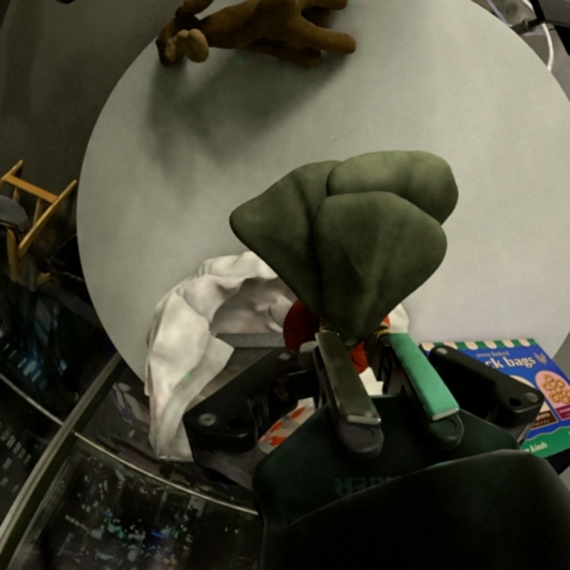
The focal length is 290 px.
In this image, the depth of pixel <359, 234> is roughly 11.1 centimetres.
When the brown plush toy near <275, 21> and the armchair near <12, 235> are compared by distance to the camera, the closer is the brown plush toy.
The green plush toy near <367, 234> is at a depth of 10.9 centimetres.
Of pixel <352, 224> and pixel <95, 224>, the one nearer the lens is pixel <352, 224>.
